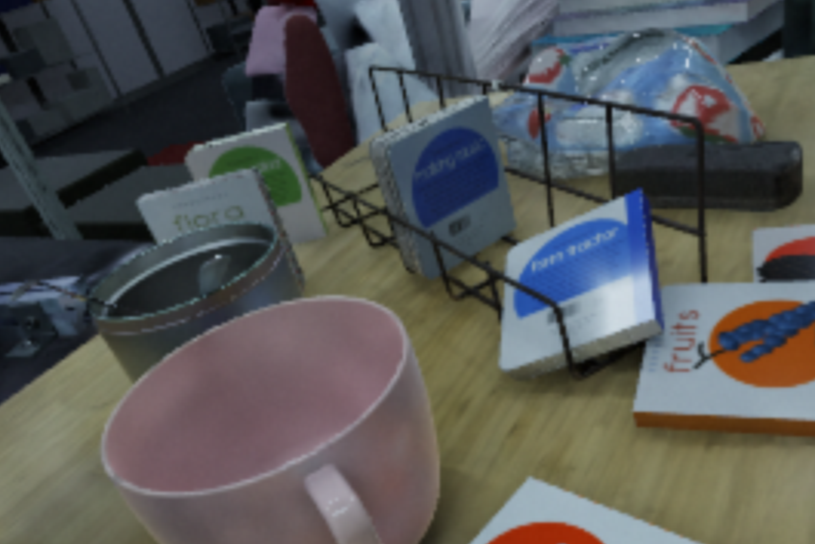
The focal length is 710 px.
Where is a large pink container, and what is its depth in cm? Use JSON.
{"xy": [238, 434], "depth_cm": 35.4}
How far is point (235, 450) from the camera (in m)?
0.353
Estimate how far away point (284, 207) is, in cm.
61.8
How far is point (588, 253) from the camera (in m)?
0.399
